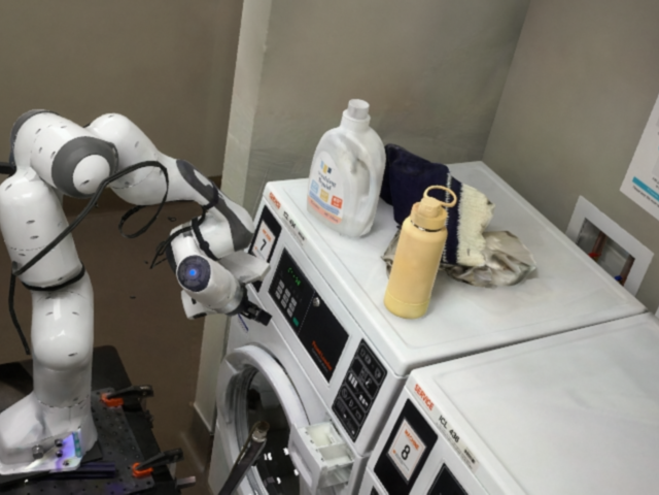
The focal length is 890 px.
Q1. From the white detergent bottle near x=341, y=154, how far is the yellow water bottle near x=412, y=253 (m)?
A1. 0.33

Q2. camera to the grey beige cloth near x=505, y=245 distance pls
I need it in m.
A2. 2.04

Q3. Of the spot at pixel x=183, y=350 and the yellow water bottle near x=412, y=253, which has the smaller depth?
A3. yellow water bottle near x=412, y=253

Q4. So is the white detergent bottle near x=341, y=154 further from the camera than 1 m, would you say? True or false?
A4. true

